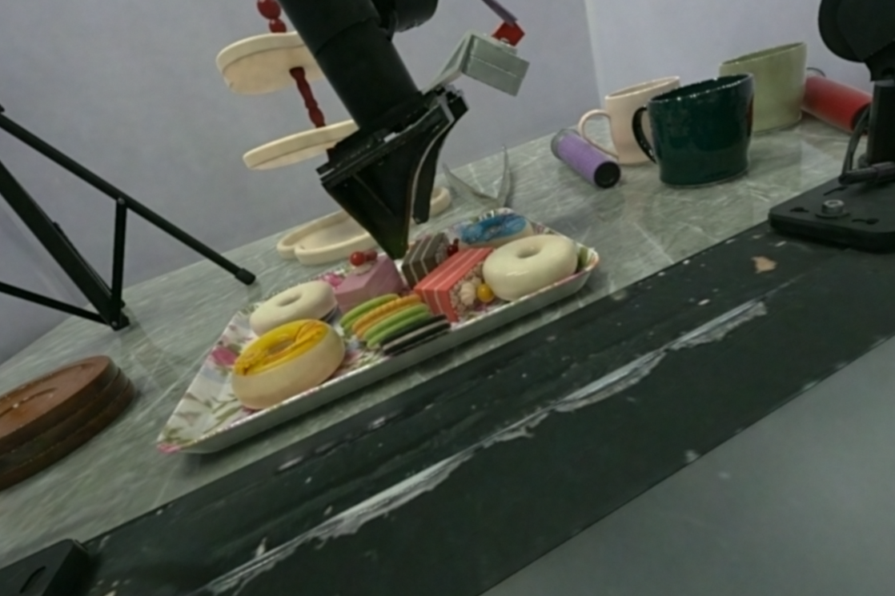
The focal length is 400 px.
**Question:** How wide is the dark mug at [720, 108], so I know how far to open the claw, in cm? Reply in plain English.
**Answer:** The physical width of the dark mug at [720, 108] comes out to 11.6 cm.

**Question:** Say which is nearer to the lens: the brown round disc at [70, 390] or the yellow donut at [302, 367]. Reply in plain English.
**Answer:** When the brown round disc at [70, 390] and the yellow donut at [302, 367] are compared by distance to the camera, the closer is the yellow donut.

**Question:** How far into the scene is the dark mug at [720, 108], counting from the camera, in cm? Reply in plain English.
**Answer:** From where the picture was taken, the dark mug at [720, 108] is about 34.6 cm away.

